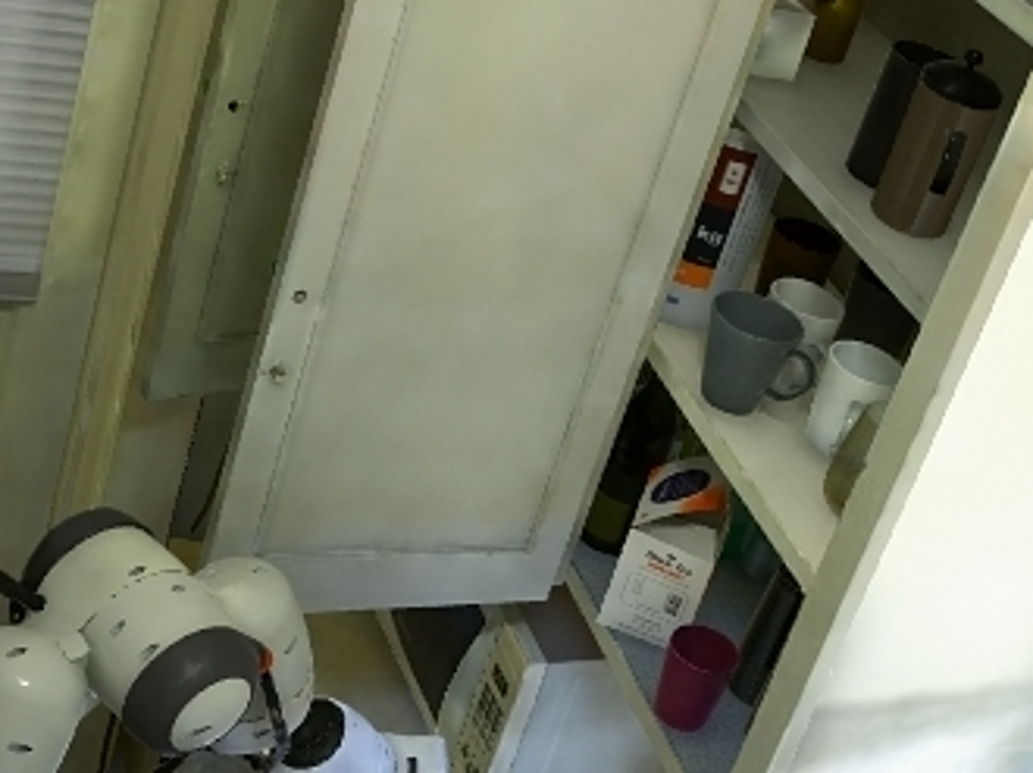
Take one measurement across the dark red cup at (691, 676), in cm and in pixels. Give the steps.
True size ≈ 10.6 cm
Edges: (667, 725), (715, 629)
Size in the image = √((715 - 667)² + (725 - 629)²) = 107 px
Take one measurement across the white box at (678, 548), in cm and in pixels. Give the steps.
True size ≈ 9.6 cm
Edges: (629, 530), (716, 562)
Size in the image = √((716 - 629)² + (562 - 530)²) = 93 px
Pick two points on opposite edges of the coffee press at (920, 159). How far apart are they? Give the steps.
True size ≈ 6.9 cm
Edges: (892, 148), (966, 178)
Size in the image = √((966 - 892)² + (178 - 148)²) = 80 px
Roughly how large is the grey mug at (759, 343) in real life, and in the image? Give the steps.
True size ≈ 11.1 cm
Edges: (759, 294), (759, 402)
Size in the image = 402 - 294 = 108 px
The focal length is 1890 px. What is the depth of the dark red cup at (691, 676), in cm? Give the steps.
Distance from the camera = focal length · true size / size in the image = 1890 · 10.6 / 107 = 187.2 cm
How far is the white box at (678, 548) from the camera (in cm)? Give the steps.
Distance from the camera = focal length · true size / size in the image = 1890 · 9.6 / 93 = 195.1 cm
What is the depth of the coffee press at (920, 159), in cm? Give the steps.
Distance from the camera = focal length · true size / size in the image = 1890 · 6.9 / 80 = 163.0 cm
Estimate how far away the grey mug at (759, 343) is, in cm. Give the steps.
Distance from the camera = focal length · true size / size in the image = 1890 · 11.1 / 108 = 194.2 cm
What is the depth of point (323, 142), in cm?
163.1
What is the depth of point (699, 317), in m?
1.994
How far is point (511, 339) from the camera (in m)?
1.844
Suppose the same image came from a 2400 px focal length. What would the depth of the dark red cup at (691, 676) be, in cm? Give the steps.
Distance from the camera = focal length · true size / size in the image = 2400 · 10.6 / 107 = 237.8 cm
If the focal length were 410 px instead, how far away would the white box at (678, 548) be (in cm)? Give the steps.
Distance from the camera = focal length · true size / size in the image = 410 · 9.6 / 93 = 42.3 cm
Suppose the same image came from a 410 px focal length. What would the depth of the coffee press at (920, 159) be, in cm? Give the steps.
Distance from the camera = focal length · true size / size in the image = 410 · 6.9 / 80 = 35.4 cm
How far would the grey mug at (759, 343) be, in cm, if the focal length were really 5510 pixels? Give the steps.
Distance from the camera = focal length · true size / size in the image = 5510 · 11.1 / 108 = 566.3 cm
